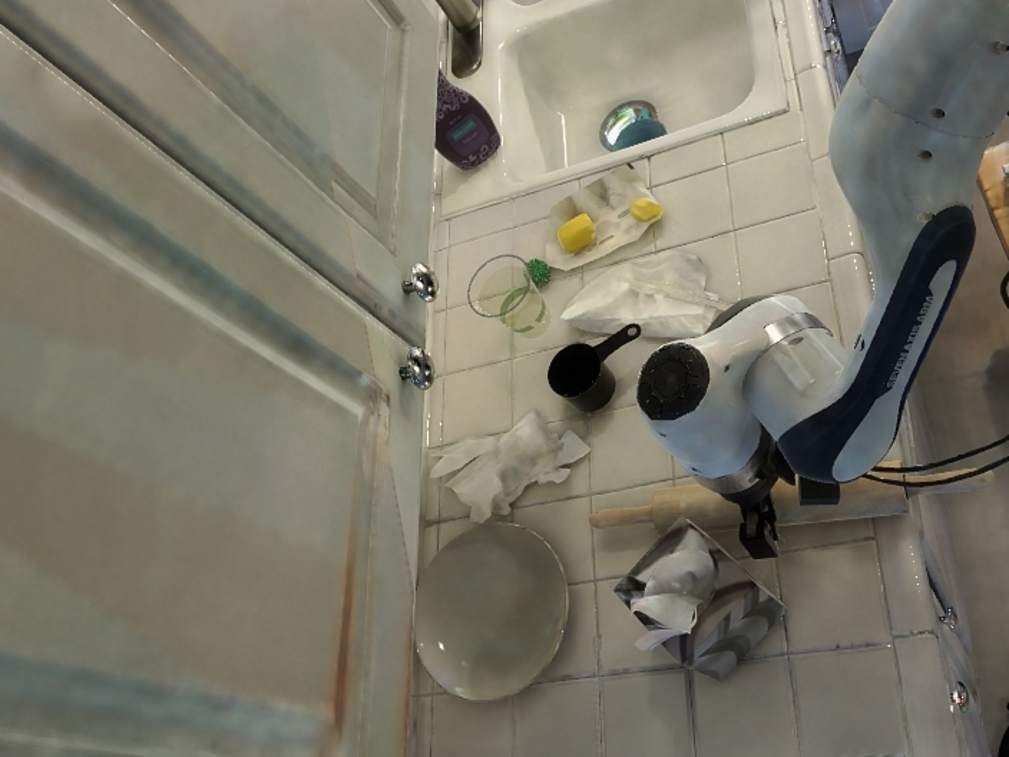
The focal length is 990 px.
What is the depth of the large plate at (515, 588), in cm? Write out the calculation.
True size ≈ 21.7 cm
Opposite edges: (491, 523), (491, 700)
Size in the image = 700 − 523 = 177 px
Distance from the camera = focal length × true size ÷ size in the image = 990 × 21.7 ÷ 177 = 121.4 cm
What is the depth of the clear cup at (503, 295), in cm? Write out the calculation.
True size ≈ 12.1 cm
Opposite edges: (487, 261), (523, 338)
Size in the image = √((523 − 487)² + (338 − 261)²) = 85 px
Distance from the camera = focal length × true size ÷ size in the image = 990 × 12.1 ÷ 85 = 140.9 cm
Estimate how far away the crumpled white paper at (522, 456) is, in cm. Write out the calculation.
True size ≈ 17.4 cm
Opposite edges: (455, 491), (572, 432)
Size in the image = √((572 − 455)² + (491 − 432)²) = 131 px
Distance from the camera = focal length × true size ÷ size in the image = 990 × 17.4 ÷ 131 = 131.5 cm
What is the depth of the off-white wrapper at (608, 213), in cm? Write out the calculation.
True size ≈ 16.7 cm
Opposite edges: (546, 248), (648, 192)
Size in the image = √((648 − 546)² + (248 − 192)²) = 116 px
Distance from the camera = focal length × true size ÷ size in the image = 990 × 16.7 ÷ 116 = 142.5 cm
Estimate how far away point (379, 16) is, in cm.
86.4
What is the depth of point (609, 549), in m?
1.21
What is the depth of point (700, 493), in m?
1.13
